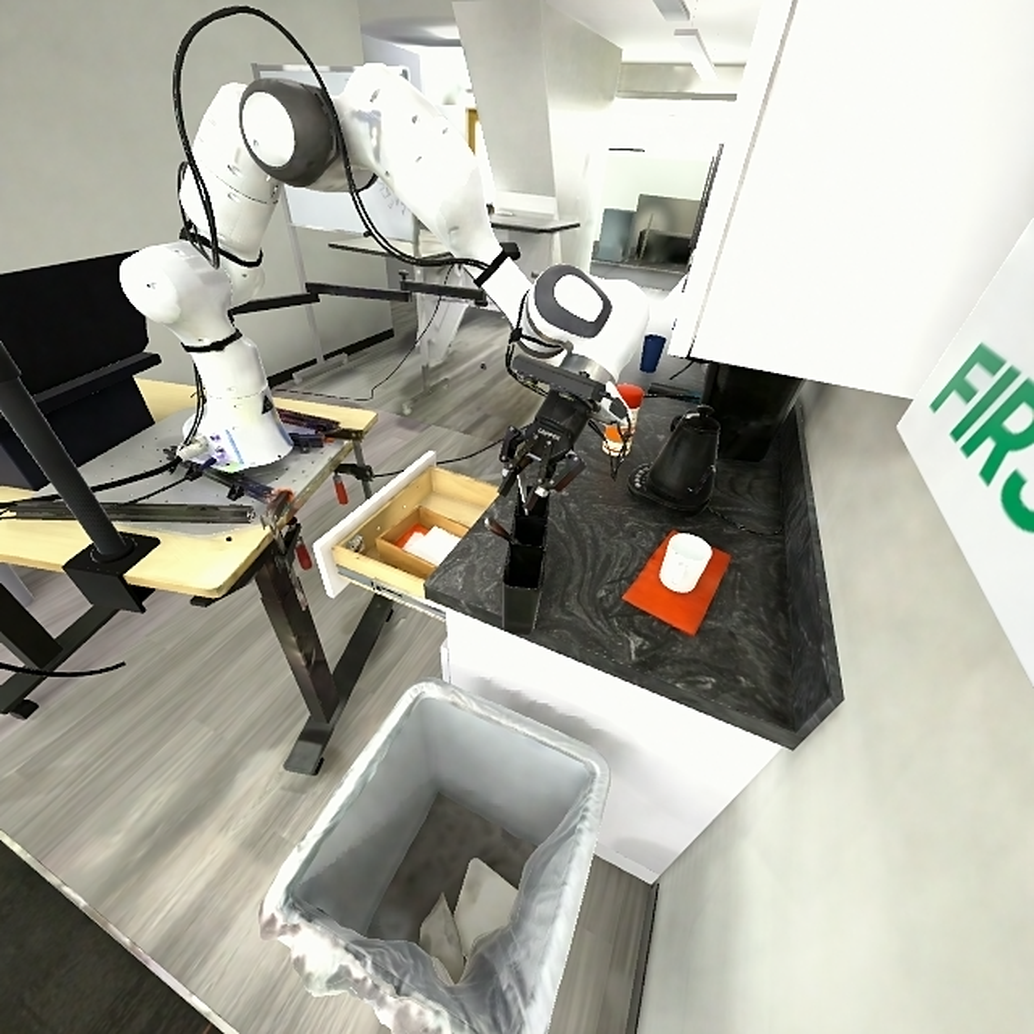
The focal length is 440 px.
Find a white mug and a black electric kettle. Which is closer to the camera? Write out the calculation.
White mug: at (682, 551), depth ≈ 82.2 cm
Black electric kettle: at (685, 467), depth ≈ 92.2 cm
Comparison: 82.2 < 92.2
Answer: white mug
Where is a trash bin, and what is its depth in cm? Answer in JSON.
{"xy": [396, 881], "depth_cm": 92.4}
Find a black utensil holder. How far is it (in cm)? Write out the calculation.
Position in the image: (525, 563)
Endpoints: (505, 559), (544, 564)
Span in the image = √((544 − 505)² + (564 − 559)²) = 39 px
Physical span ≈ 6.4 cm
Distance = focal length × physical span ÷ span in the image = 440 × 6.4 ÷ 39 = 72.2 cm
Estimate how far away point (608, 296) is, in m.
0.62
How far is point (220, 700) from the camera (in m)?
1.47
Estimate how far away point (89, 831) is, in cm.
117.5
